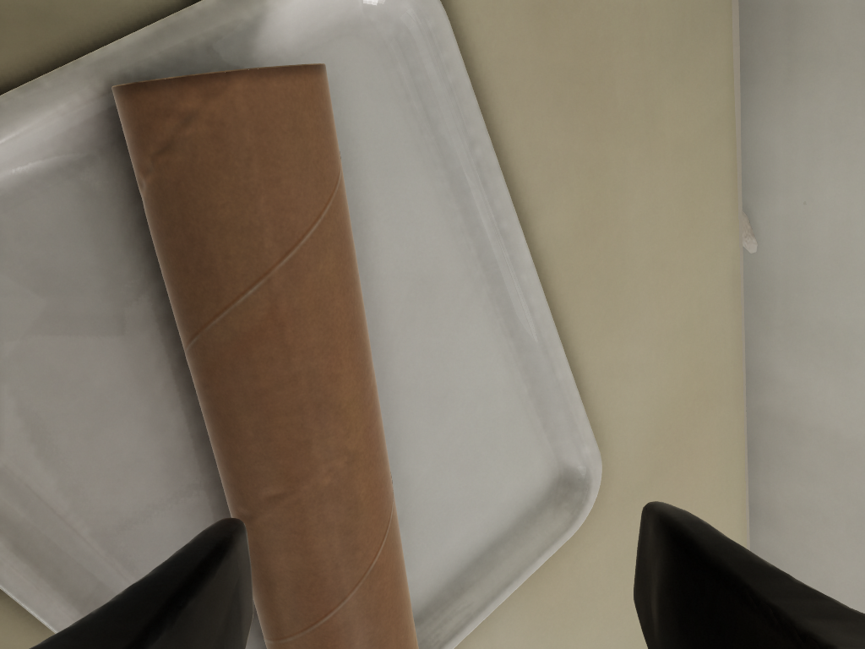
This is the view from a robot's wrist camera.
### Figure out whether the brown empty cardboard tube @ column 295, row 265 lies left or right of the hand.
It's left for the brown empty cardboard tube @ column 295, row 265.

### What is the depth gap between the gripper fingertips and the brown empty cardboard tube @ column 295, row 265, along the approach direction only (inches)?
Around 1.8 inches to go.

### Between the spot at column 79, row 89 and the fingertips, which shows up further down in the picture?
The fingertips are further down in the picture.

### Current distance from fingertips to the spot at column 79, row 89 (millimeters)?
137 millimeters away.

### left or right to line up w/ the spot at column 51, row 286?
Hmm, left.

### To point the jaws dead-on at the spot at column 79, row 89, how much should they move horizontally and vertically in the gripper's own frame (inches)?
To line the gripper up with the spot at column 79, row 89 in its own frame, it should move 3.3 inches to the left and 3.5 inches up.

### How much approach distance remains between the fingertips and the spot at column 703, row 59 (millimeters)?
Estimated 195 millimeters.

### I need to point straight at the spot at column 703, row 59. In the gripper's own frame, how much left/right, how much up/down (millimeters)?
To center the spot at column 703, row 59 on the tool axis, the gripper moves 122 millimeters to the right and 117 millimeters up.

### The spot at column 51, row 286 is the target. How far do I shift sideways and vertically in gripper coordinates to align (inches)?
In the gripper's frame, pointing the fingers straight at the spot at column 51, row 286 calls for a shift of 4.0 inches to the left and 1.6 inches up.

